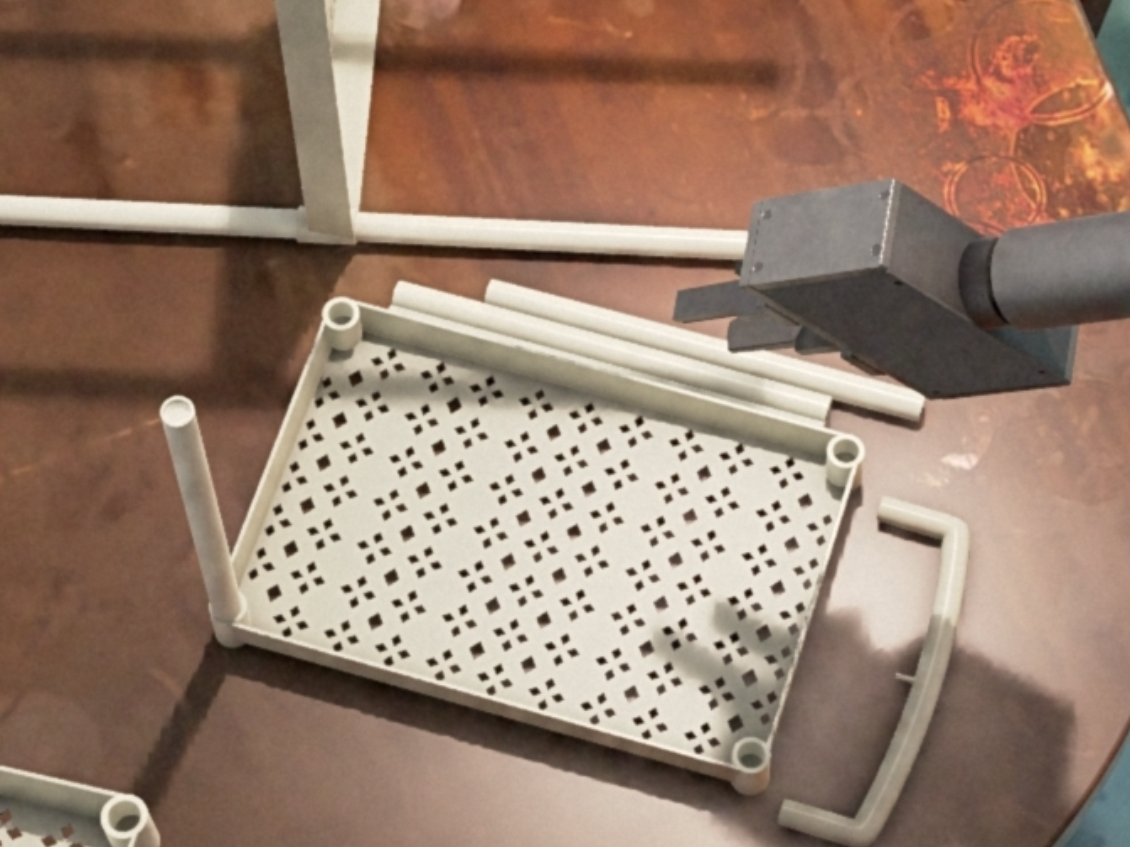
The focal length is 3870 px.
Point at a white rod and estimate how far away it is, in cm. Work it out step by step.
Location: (524, 303)
Endpoints: (486, 293), (922, 408)
Size in pixels = √((922 - 486)² + (408 - 293)²) = 451 px
Physical size ≈ 24.5 cm
Distance = focal length × physical size / size in pixels = 3870 × 24.5 / 451 = 210.2 cm
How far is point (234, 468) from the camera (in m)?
2.08
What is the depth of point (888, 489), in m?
2.07
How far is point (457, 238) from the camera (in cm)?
212.5
